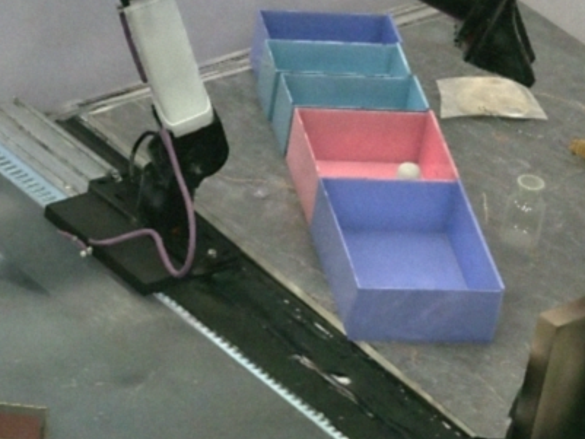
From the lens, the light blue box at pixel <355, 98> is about 462 centimetres away.
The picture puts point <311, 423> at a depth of 411 centimetres.
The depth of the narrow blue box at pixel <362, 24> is 475 centimetres.
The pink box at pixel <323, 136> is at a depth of 455 centimetres.
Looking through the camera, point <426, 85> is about 476 centimetres away.
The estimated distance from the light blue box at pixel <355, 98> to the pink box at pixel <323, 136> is 10 centimetres.
